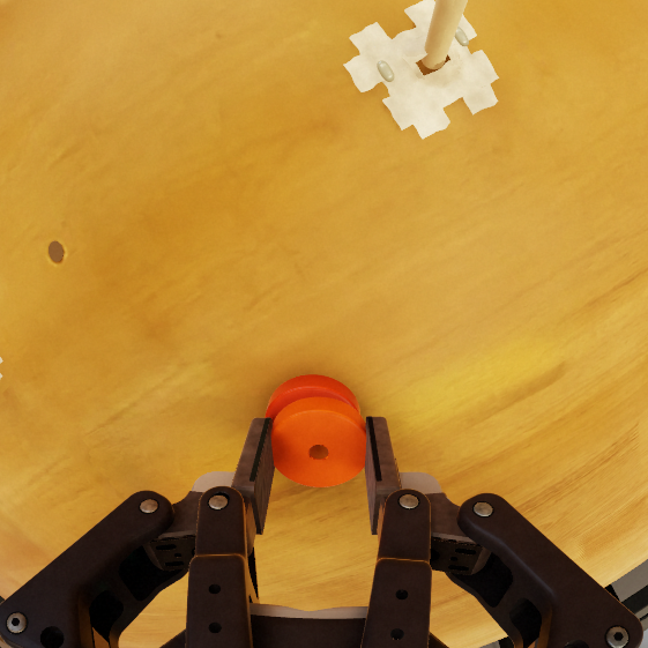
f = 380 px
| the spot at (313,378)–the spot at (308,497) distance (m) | 0.07 |
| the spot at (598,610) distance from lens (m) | 0.05 |
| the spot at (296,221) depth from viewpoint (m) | 0.12 |
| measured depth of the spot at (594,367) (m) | 0.14 |
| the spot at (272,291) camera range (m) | 0.13 |
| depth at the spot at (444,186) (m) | 0.12 |
